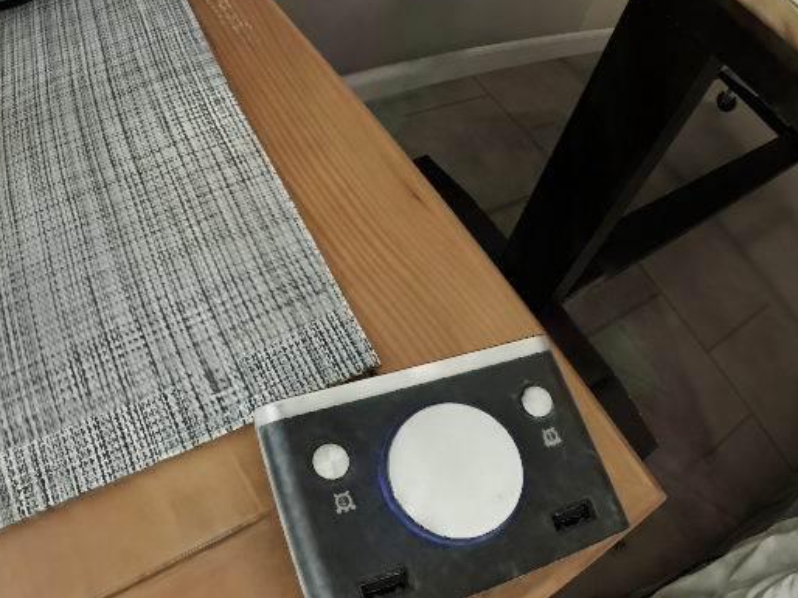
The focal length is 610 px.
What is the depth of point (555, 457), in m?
0.177
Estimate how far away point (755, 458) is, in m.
1.020
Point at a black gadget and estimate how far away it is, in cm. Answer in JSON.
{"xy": [437, 530], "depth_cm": 15.5}
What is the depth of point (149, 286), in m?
0.242
